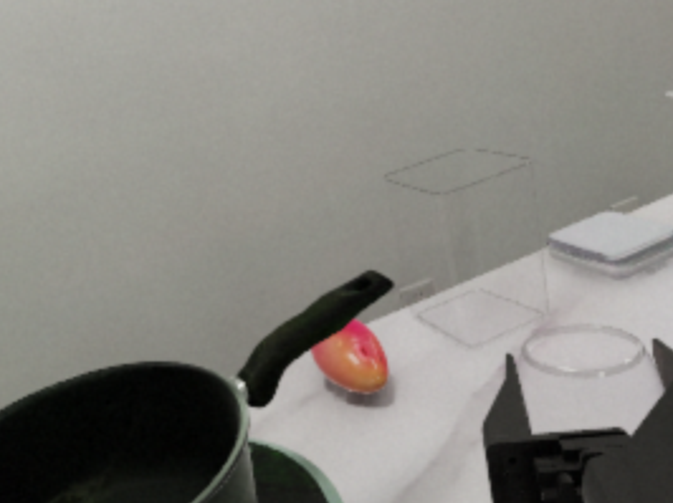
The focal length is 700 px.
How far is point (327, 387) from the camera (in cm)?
69.3
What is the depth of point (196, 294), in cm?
149.1
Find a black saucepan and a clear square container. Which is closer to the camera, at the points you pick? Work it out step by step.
Black saucepan: pixel (153, 496), depth ≈ 48.6 cm
Clear square container: pixel (466, 236), depth ≈ 66.7 cm
Compare the depths: 48.6 < 66.7
Answer: black saucepan
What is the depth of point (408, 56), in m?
1.59
